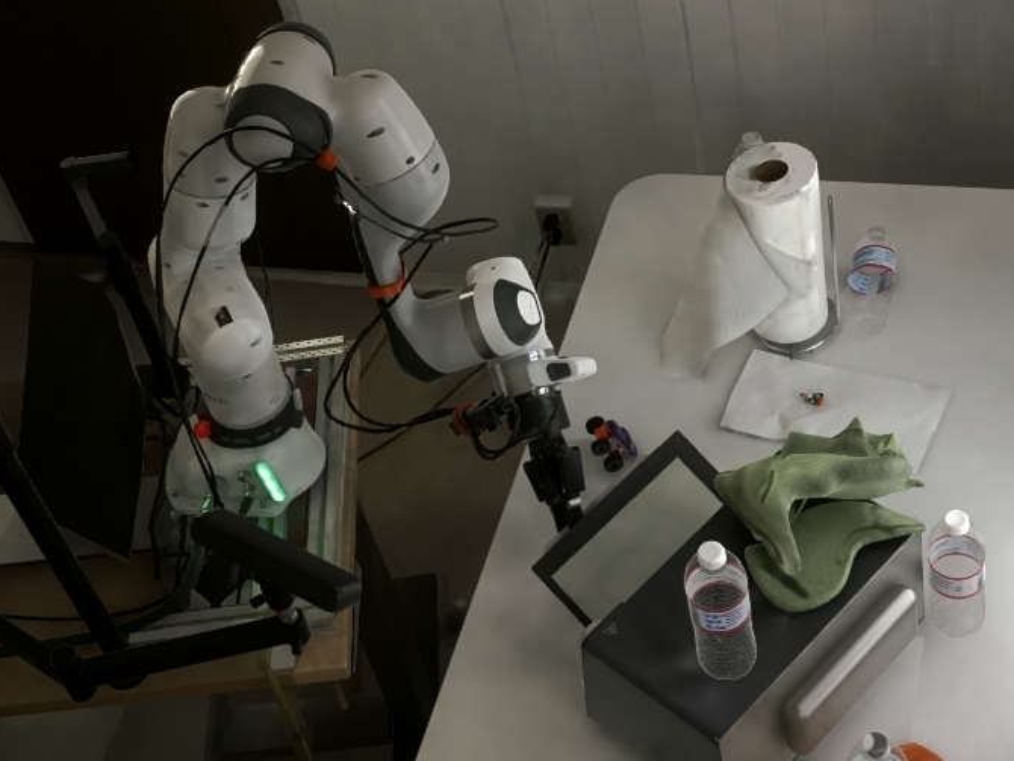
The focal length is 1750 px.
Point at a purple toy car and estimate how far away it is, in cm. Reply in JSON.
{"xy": [604, 431], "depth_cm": 236.1}
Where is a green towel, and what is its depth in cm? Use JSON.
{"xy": [816, 466], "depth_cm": 190.8}
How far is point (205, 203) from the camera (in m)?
2.065
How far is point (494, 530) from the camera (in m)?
3.312
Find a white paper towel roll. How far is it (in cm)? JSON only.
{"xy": [760, 257], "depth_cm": 235.1}
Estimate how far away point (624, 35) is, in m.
3.219
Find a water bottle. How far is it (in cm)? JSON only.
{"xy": [718, 657], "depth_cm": 185.2}
